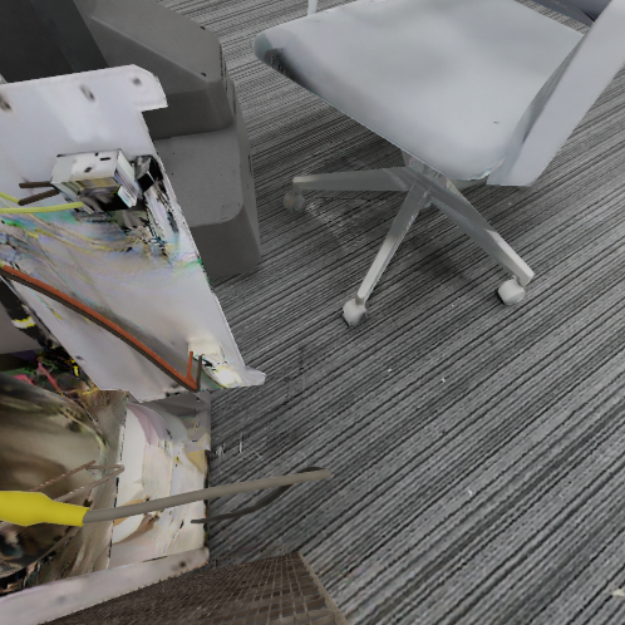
- Looking from the camera, how much further away is the spot at pixel <497, 245> than the spot at pixel <14, 252>?
- Looks like 20.6 in.
- Looking from the camera, how much further away is the spot at pixel <152, 274> than the yellow-green wire at <11, 211>?
- Looks like 3.5 in.
- Looking from the camera, how much further away is the spot at pixel <374, 74> than the spot at pixel <117, 478>?
- Looks like 3.1 in.
- Who's closer to the camera, the spot at pixel <160, 432> or the spot at pixel <161, 344>?
- The spot at pixel <161, 344>, it seems.
- Find the distance between the yellow-green wire at <11, 211> and the spot at pixel <374, 74>.
- Around 21.1 in.
- Measure how far the spot at pixel <152, 274> and the spot at pixel <14, 252> are from each other.
- Close to 4.0 in.
